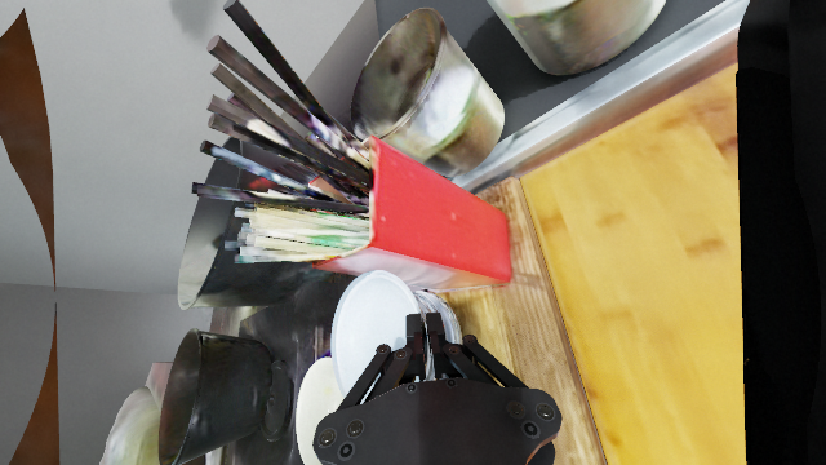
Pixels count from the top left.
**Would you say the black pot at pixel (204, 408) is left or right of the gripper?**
left

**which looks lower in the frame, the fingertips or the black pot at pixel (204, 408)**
the black pot at pixel (204, 408)

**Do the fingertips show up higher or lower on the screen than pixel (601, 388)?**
higher

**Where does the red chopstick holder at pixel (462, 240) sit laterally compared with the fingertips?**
right 3.5 cm

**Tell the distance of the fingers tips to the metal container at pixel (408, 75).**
27.0 cm

